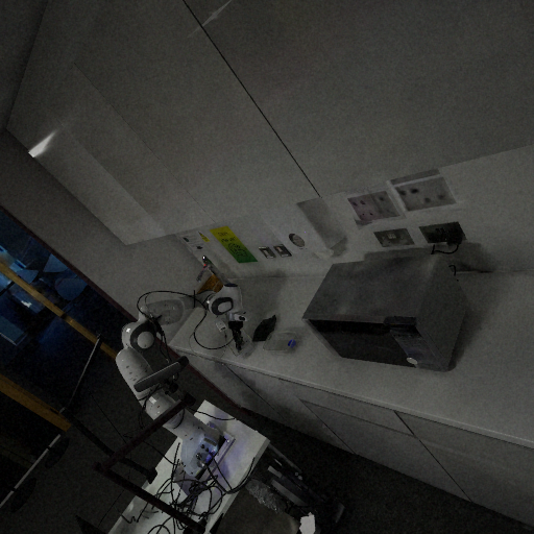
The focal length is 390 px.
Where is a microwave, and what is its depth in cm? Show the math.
Position in the image: (375, 319)
Opposite edges: (315, 294), (464, 316)
Apparent size = √((464 − 315)² + (316 − 294)²) = 151 px
Actual size ≈ 50.6 cm
Depth = focal length × actual size ÷ apparent size = 390 × 50.6 ÷ 151 = 130.7 cm
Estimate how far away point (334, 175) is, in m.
1.05
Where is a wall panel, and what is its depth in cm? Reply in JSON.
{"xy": [225, 126], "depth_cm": 113.7}
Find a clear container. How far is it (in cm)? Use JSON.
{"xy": [277, 338], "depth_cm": 187.6}
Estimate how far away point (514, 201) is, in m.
1.15
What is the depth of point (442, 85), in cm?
73.1
